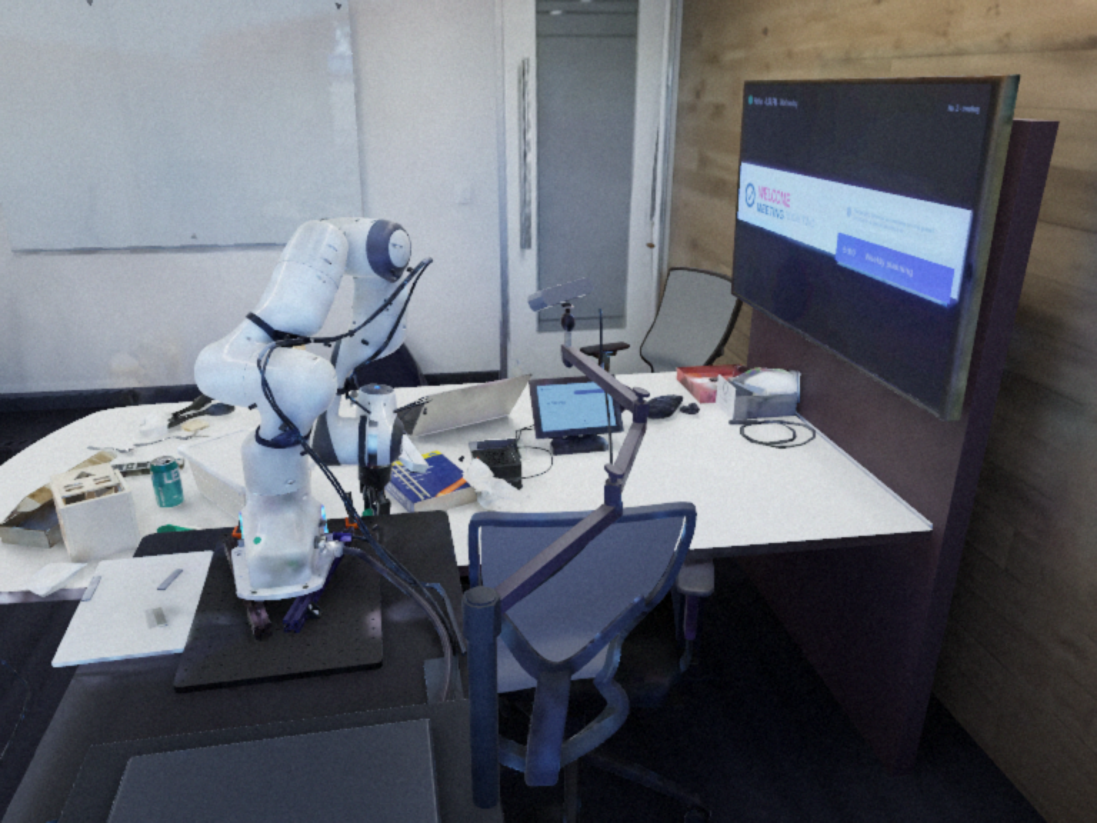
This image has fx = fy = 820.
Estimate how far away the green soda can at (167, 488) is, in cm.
200.4
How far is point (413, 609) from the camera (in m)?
1.42
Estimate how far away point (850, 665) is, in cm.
241.5
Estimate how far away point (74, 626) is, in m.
1.35
